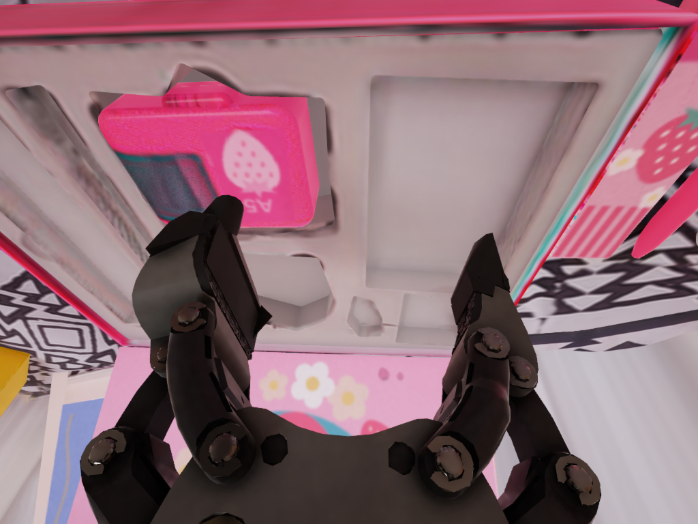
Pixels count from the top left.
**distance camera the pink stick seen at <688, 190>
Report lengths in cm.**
About 19.2 centimetres from the camera.

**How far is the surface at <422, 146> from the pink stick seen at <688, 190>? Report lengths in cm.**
About 17.7 centimetres, straight-line.

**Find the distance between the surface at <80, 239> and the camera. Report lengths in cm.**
Close to 20.7 centimetres.

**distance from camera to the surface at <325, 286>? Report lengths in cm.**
Looks like 24.7 centimetres.

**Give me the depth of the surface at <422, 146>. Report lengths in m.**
0.150 metres from the camera.

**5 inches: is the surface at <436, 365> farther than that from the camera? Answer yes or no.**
Yes.

